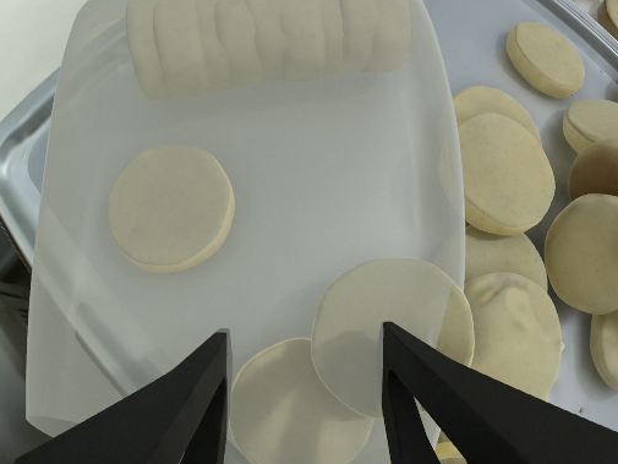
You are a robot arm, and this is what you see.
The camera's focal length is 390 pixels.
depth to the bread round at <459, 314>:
4.4 inches
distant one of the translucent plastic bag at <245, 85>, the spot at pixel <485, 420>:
the translucent plastic bag at <245, 85>
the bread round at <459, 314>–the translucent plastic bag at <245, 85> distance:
3.8 inches
